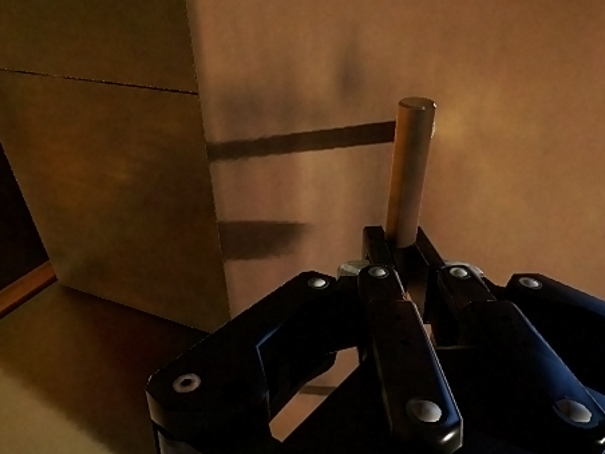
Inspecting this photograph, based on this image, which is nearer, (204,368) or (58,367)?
(204,368)

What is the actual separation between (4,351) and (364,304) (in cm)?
82.5

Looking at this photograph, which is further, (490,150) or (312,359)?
(490,150)

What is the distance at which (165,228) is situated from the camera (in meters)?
0.645

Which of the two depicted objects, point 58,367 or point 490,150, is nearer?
point 490,150

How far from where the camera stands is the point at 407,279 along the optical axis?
0.160 m

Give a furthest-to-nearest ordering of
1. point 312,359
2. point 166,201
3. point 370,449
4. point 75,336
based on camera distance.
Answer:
point 75,336
point 166,201
point 312,359
point 370,449

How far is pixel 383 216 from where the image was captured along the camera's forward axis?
181 millimetres

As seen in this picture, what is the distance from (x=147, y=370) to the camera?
2.262 ft

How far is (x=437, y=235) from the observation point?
0.574ft

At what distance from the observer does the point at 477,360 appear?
94 millimetres

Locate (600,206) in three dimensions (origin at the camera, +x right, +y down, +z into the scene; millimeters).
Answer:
(103, -7, 144)

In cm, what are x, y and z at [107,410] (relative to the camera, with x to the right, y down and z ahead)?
(-28.1, 26.5, 63.1)

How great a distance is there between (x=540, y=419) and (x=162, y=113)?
538 millimetres

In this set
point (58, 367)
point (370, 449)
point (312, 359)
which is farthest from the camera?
point (58, 367)

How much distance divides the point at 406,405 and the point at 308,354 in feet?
0.185

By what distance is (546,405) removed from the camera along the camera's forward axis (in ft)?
0.238

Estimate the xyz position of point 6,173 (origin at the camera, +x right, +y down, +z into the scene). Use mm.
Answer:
(-544, -99, 803)

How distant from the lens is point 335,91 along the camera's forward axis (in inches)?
6.35

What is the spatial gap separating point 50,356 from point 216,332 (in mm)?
758

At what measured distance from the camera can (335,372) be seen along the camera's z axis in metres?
0.248

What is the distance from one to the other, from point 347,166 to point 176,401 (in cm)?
11.9

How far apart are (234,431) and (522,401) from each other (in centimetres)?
5.3
